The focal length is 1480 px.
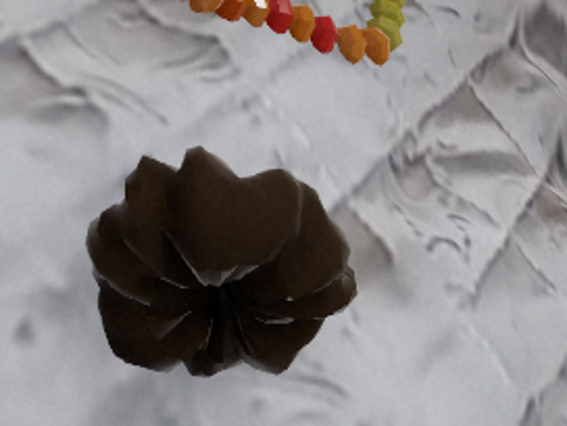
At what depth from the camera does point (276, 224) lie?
229 mm

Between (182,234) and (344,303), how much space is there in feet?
0.10

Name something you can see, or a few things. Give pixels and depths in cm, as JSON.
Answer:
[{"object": "brown scrunchie", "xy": [211, 278], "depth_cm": 22.9}]

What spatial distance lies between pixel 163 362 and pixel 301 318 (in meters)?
0.02

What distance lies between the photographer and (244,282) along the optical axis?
23.6 centimetres

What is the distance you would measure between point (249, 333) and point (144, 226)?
0.03 m

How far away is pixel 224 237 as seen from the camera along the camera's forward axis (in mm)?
225

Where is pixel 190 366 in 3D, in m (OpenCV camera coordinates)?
(-0.015, 0.025, 0.250)

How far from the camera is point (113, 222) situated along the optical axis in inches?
9.12

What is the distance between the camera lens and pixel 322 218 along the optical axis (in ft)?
0.78

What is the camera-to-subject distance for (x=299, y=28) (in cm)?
30.9

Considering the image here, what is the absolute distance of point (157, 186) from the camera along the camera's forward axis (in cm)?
23.0

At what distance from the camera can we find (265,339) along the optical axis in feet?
0.79

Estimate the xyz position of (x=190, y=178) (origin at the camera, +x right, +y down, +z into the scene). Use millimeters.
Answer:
(-14, -5, 227)
